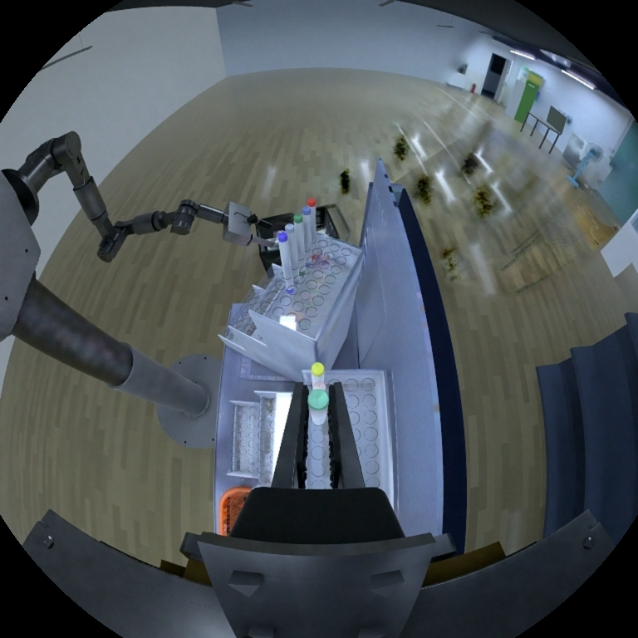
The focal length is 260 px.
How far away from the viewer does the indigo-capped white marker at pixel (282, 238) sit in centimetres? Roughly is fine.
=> 26 cm
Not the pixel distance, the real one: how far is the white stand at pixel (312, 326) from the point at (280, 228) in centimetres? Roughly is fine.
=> 173 cm
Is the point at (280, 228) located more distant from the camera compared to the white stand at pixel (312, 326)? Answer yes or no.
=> Yes
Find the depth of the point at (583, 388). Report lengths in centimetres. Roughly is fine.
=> 93 cm
